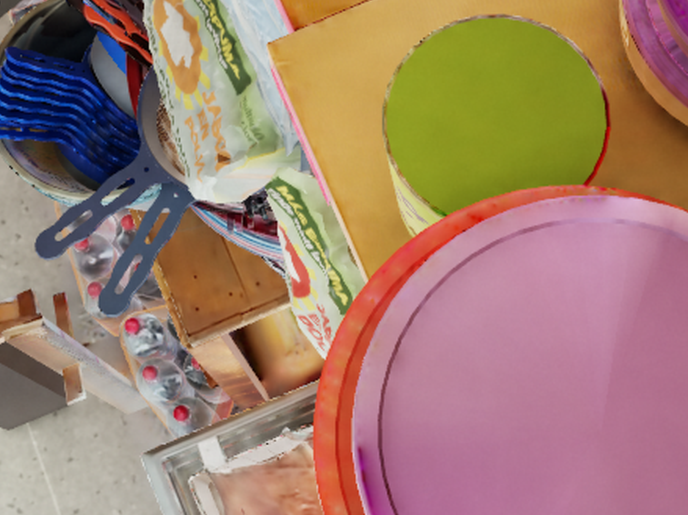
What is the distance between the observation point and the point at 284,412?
170.2 cm

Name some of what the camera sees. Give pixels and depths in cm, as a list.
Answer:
- food tub [669,378]: 33.5 cm
- blue strainer [50,249]: 102.2 cm

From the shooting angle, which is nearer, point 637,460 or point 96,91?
point 637,460

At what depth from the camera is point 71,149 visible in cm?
141.7

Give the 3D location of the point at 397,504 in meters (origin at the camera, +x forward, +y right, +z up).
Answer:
(0.329, 0.014, -0.065)

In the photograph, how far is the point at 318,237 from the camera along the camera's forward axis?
2.373 ft

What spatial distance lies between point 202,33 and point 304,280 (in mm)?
188

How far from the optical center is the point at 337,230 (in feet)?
2.35

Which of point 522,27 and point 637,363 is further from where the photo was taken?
point 522,27

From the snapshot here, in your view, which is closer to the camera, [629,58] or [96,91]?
[629,58]

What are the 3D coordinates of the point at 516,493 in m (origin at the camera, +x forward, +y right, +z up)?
(0.329, 0.045, -0.061)

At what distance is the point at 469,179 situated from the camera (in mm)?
433

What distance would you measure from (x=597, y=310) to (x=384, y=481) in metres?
0.07

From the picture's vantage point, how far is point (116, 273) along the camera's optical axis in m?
1.02

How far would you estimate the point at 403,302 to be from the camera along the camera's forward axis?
0.34m

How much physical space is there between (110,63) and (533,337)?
3.585 ft

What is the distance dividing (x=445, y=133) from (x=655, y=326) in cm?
12.6

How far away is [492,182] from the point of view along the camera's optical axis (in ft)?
1.42
